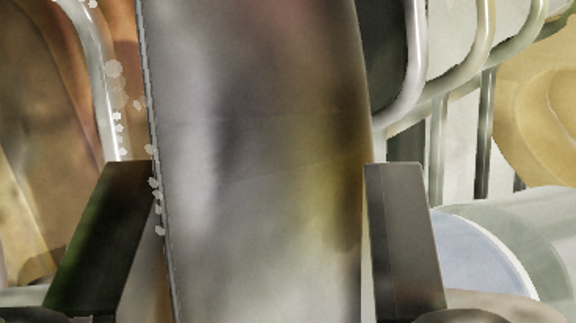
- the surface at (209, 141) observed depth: 13.7 centimeters
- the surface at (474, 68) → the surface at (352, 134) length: 13.7 centimeters
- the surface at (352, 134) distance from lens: 15.4 centimeters
